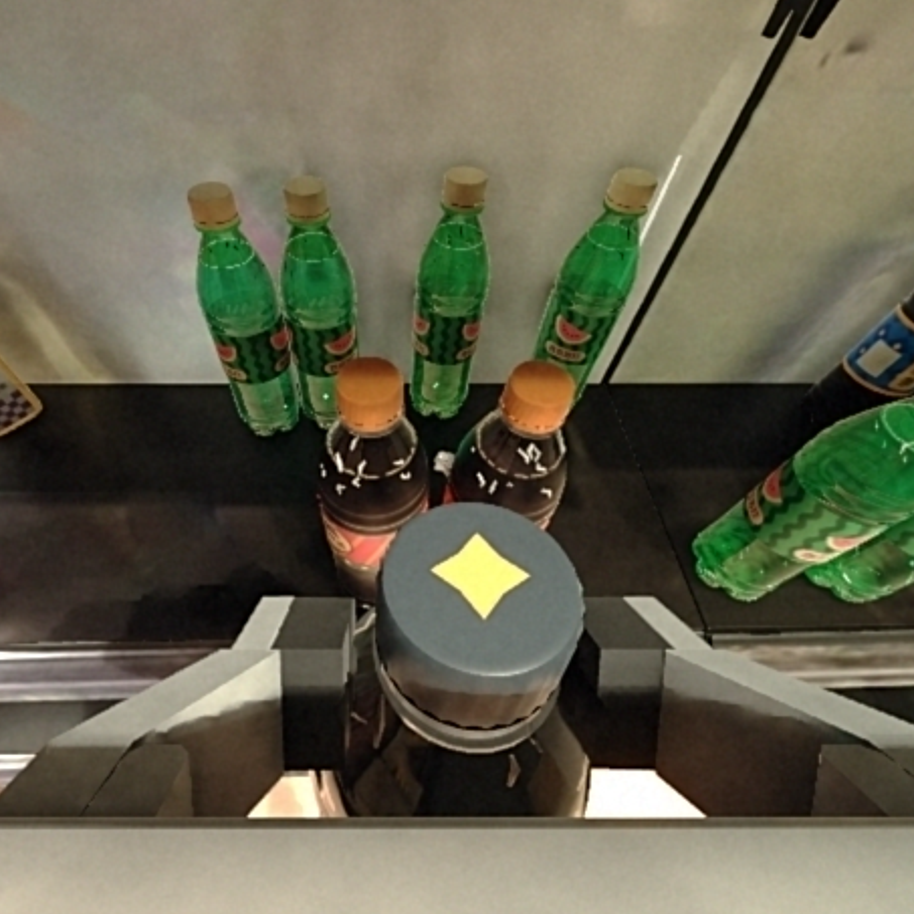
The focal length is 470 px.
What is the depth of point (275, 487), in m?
0.446
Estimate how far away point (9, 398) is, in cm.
45.5
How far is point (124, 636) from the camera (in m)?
0.361
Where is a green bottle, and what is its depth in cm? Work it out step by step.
Pixel: (596, 259)
Opposite edges: (555, 283), (619, 315)
Apparent size = √((619 − 555)² + (315 − 283)²) = 72 px
Physical size ≈ 6.0 cm
Distance from the camera = focal length × physical size / apparent size = 470 × 6.0 / 72 = 39.2 cm
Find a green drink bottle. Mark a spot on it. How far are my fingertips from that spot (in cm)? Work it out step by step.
Where the fingertips would meet: at (454, 635), depth ≈ 8.0 cm
Green drink bottle: at (749, 549), depth ≈ 34.1 cm
Forward = object depth − fingertip depth = 34.1 − 8.0 = 26.1 cm
Right of the fingertips ≈ 24.7 cm
Down from the fingertips ≈ 4.7 cm
Straight-line distance = √(forward² + right² + down²) = √(26.1² + 24.7² + 4.7²) = 36.2 cm
